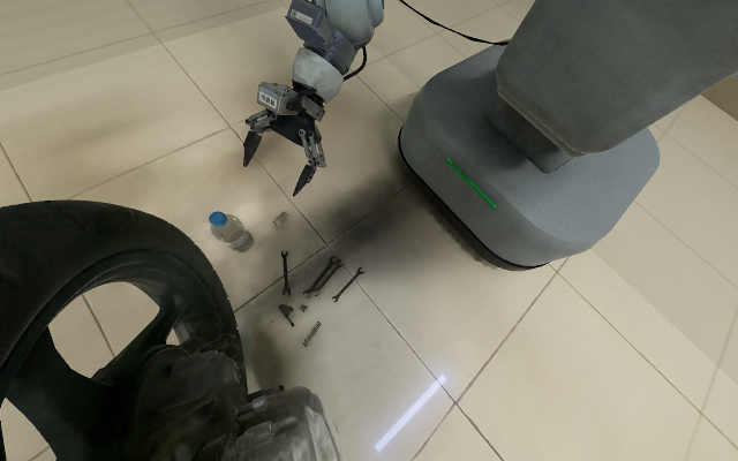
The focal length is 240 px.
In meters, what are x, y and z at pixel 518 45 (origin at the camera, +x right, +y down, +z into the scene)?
(0.201, -0.249, 0.328)

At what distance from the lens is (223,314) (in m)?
0.458

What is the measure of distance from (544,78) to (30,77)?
1329 mm

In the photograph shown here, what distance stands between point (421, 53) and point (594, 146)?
960 mm

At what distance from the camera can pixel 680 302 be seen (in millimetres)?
781

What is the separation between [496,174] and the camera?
0.533 metres

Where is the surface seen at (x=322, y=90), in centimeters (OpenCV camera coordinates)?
(-6.8, -20.5, 35.6)

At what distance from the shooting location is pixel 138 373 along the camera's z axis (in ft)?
0.807

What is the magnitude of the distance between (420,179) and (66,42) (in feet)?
4.014

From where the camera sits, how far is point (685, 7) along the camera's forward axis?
21.3 centimetres

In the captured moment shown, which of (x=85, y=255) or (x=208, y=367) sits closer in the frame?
(x=85, y=255)

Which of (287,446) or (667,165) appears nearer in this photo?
(287,446)

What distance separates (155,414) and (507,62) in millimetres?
594

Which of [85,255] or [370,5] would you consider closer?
[85,255]

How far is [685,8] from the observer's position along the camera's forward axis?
0.214 metres

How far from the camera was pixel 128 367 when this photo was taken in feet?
0.824

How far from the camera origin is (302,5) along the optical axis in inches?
11.23

